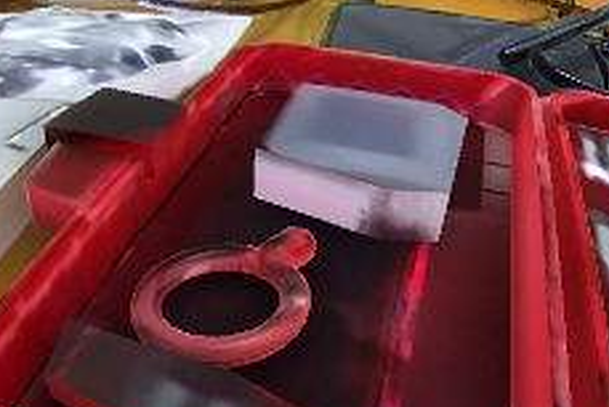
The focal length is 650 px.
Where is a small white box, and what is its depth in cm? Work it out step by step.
Pixel: (328, 150)
Edges: (263, 136), (451, 181)
Span in pixels = √((451 − 263)² + (181 − 136)²) = 193 px
True span ≈ 4.8 cm
Depth = focal length × true span / span in pixels = 650 × 4.8 / 193 = 16.2 cm
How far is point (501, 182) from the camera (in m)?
0.177
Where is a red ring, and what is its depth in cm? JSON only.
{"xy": [238, 349], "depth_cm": 11.4}
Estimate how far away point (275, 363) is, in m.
0.119
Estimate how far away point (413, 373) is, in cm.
11.9
